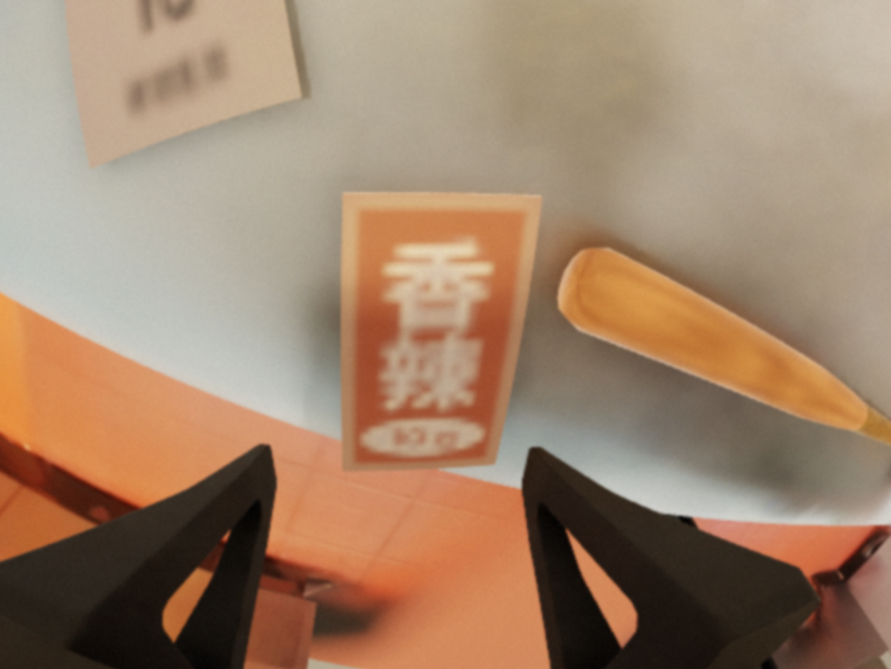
Query: Give me the in-plane correction for aiming the gripper at the small orange-red packet at (400,288). Round it. Answer in a sentence.
Result: You'd go 0 cm to the right and 4 cm up.
Query: Starting from the current fingertip position, how should the arm move in the gripper frame to reach the surface at (416,243)? Round it. Reply in plain English.
Result: 0 cm to the right, 5 cm up and 2 cm forward, relative to the hand.
Query: To get my fingers lined up with the surface at (183,103), which way and how far do I move sideways? Round it. Tell me briefly.
Result: 5 cm to the left or so.
Query: What is the surface at (188,58)'s position relative to the fingertips, in the tool frame? Round it. Answer in a sentence.
Result: The fingertips need to go 5 cm to the left, 10 cm up and 2 cm forward.
Query: If the hand keeps moving straight where it points, how far until the fingertips are level with the small orange-red packet at (400,288)? Round it. Tell me briefly.
Result: 2 cm along the approach axis.
